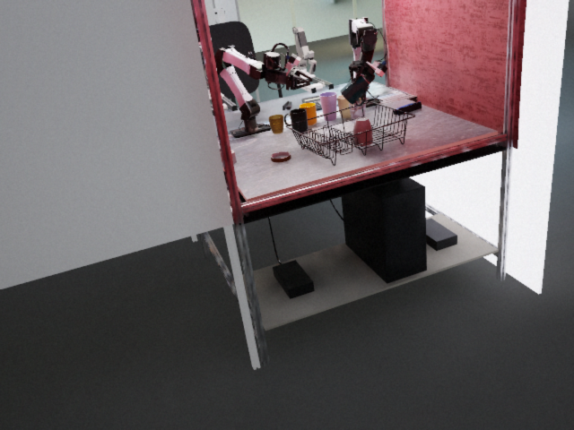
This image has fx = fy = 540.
Range to point (245, 265)? Tell me briefly.
The distance between the lens and point (245, 265) is 6.8 feet.

Range to point (427, 130)? Tell me briefly.
The distance between the lens and point (427, 130) is 7.9 feet.

Range to point (252, 202)? Tell me briefly.
The distance between the lens and point (252, 202) is 6.6 feet.

Range to point (504, 133)? Tell me briefly.
The distance between the lens and point (504, 133) is 7.5 feet.

Range to point (393, 249)? Tell me briefly.
The distance between the lens and point (393, 249) is 7.7 feet.

Range to point (396, 136)? Tell me briefly.
The distance between the lens and point (396, 136) is 7.6 feet.

